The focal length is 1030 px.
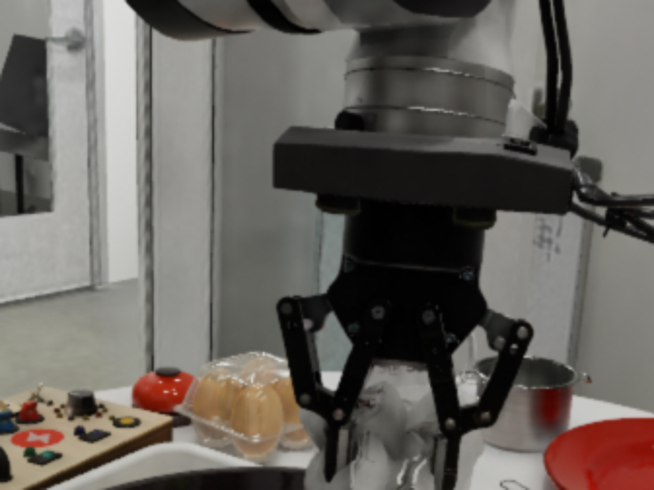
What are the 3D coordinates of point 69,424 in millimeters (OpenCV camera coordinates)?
(-212, 150, 875)

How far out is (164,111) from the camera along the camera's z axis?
2.173 m

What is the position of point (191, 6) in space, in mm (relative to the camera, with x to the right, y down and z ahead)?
(-61, -108, 492)

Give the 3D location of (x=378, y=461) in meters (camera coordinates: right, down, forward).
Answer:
(0.027, 0.114, 0.536)

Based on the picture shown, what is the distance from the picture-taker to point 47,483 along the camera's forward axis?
0.772m

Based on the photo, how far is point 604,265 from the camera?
5.940ft

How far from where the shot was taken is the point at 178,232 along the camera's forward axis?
7.194 feet

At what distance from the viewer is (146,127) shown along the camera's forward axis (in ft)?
7.634

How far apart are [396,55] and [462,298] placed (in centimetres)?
12.6

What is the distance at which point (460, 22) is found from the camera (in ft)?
1.628

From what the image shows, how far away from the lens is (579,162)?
1.803 meters

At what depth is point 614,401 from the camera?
6.004 ft

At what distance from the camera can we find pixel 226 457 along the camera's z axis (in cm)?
80.8
